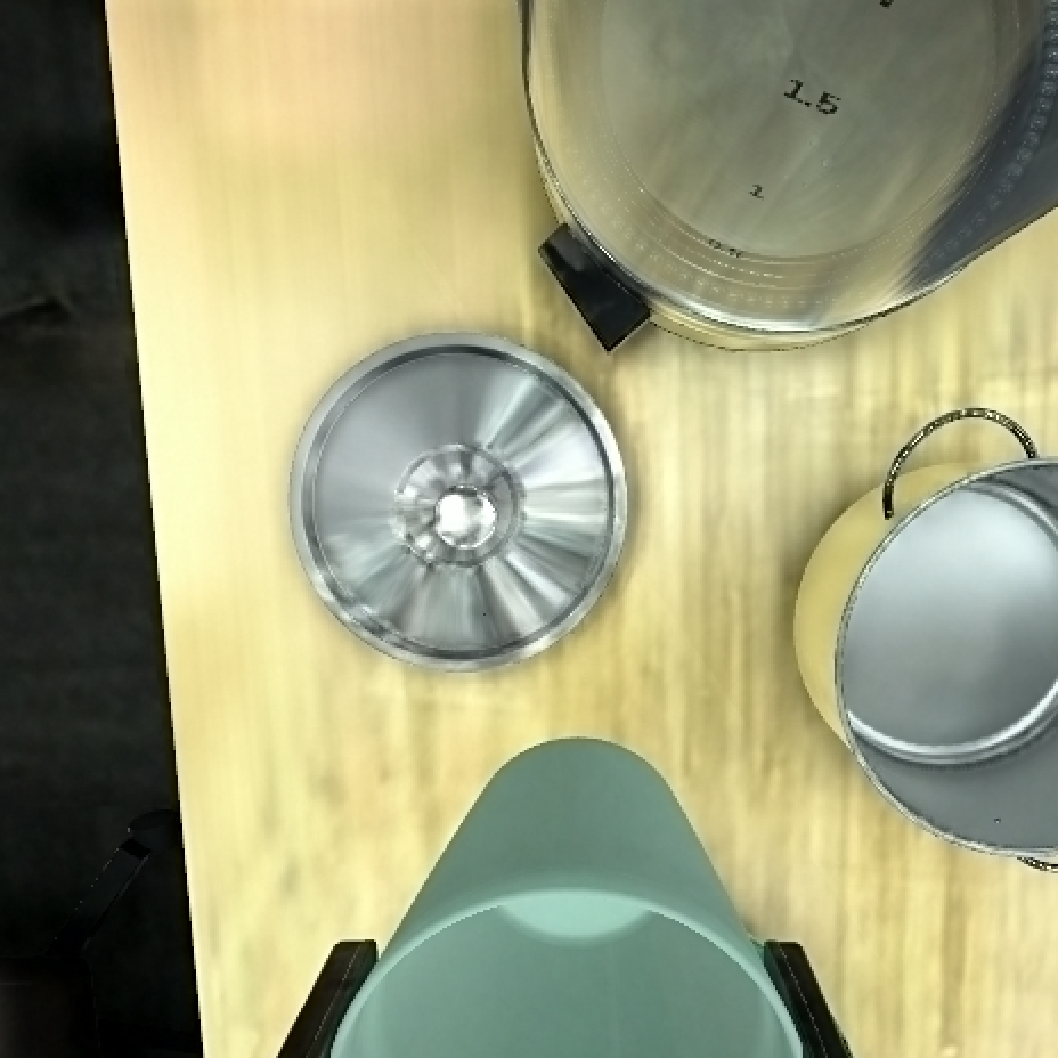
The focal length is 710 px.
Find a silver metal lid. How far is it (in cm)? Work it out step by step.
Location: (452, 466)
Opposite edges: (337, 380), (578, 622)
Span in the image = √((578 - 337)² + (622 - 380)²) = 342 px
Real span ≈ 11.8 cm
Distance from the camera = focal length × real span / span in the image = 710 × 11.8 / 342 = 24.5 cm
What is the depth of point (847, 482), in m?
0.256
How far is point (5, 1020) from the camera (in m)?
0.785
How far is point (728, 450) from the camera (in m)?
0.255
